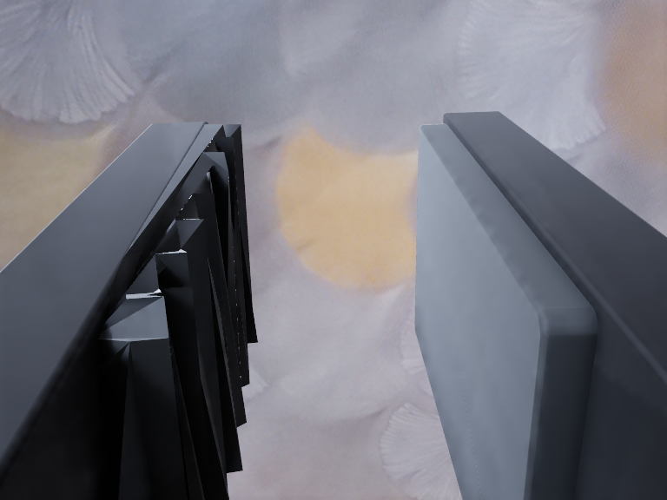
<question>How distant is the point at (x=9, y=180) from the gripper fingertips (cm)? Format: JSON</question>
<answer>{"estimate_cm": 14.5}</answer>
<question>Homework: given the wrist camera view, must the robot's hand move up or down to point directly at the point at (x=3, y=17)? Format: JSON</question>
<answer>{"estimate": "up"}</answer>
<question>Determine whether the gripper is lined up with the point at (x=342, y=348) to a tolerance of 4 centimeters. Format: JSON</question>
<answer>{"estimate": false}</answer>
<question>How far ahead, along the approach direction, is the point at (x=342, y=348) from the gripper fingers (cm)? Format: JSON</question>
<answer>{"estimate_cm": 12.7}</answer>
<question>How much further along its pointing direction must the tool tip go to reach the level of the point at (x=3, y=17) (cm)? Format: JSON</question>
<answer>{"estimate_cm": 11.4}</answer>
